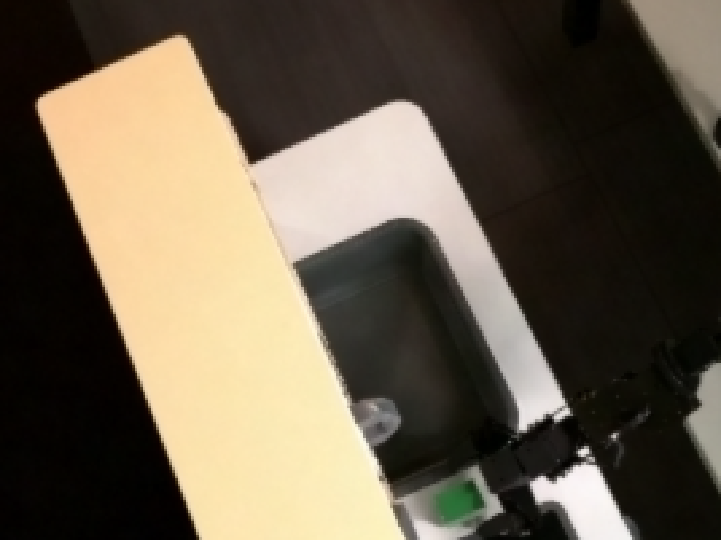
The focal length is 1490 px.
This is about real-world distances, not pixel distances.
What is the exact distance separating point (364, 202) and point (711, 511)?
700mm

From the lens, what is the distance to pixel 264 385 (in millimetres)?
986

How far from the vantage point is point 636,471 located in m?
1.89

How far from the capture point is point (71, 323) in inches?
79.26

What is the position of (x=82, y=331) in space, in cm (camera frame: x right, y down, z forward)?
(-37.9, 8.5, 200.8)

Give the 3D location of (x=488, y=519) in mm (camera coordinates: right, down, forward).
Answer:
(108, 213, 1297)

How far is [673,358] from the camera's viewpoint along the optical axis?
45.78 inches

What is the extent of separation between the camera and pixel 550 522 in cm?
133.4

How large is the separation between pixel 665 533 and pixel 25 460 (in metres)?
0.82

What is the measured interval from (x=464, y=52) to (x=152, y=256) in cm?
113.2

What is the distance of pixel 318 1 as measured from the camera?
83.45 inches

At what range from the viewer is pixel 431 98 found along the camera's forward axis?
206.0 cm

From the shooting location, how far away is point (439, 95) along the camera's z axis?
2.06 meters

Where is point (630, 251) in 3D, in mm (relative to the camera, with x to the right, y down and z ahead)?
(349, -26, 1972)

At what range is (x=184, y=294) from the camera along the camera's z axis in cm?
101.0
